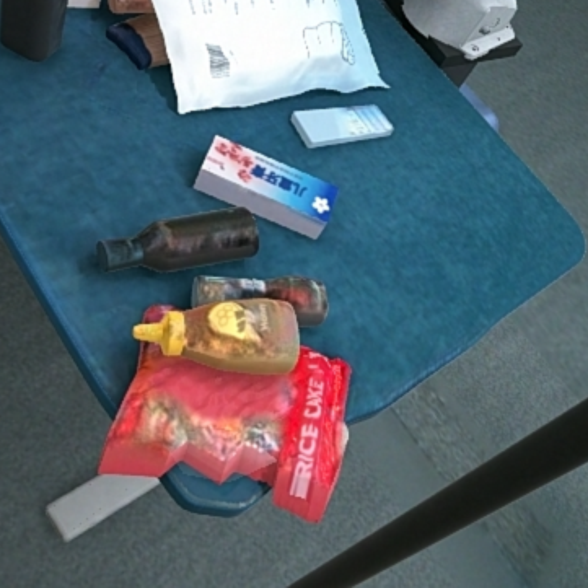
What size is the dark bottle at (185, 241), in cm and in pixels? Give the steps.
Physical span ≈ 11.6 cm
Endpoints: (143, 249), (256, 229)
Span in pixels = sqrt((256 - 143)^2 + (249 - 229)^2) = 115 px
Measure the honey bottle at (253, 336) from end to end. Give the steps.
Physical span ≈ 10.4 cm
Endpoints: (184, 336), (299, 336)
Span in pixels = 299 - 184 = 115 px
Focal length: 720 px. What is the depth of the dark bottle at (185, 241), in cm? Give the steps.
Depth = focal length * physical span / span in pixels = 720 * 11.6 / 115 = 72.6 cm
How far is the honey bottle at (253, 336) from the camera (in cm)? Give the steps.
Depth = focal length * physical span / span in pixels = 720 * 10.4 / 115 = 65.1 cm
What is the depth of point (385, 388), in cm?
75.4
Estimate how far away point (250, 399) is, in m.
0.662
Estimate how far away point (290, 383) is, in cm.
68.2
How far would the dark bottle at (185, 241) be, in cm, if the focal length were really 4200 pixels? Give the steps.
Depth = focal length * physical span / span in pixels = 4200 * 11.6 / 115 = 423.7 cm
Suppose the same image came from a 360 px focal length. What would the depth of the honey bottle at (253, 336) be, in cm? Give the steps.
Depth = focal length * physical span / span in pixels = 360 * 10.4 / 115 = 32.6 cm
